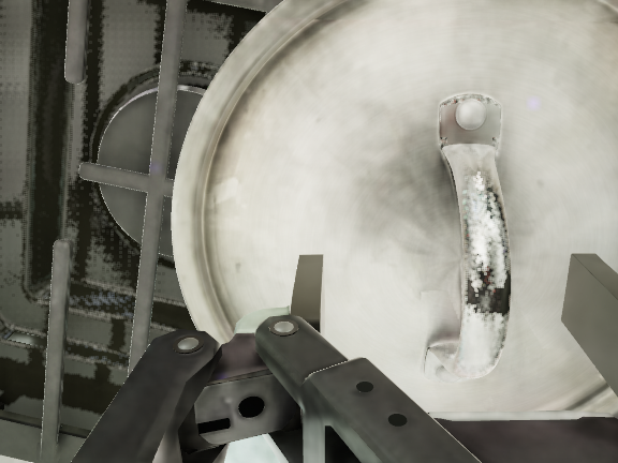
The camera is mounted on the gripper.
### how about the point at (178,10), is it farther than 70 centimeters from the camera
Nope.

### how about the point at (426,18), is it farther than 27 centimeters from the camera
Nope.

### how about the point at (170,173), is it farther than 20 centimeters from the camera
Yep.

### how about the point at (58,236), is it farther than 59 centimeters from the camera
Nope.

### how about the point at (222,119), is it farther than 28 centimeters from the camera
Nope.

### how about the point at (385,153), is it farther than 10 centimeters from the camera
Yep.

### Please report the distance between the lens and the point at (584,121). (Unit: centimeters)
Roughly 17.8 centimeters.

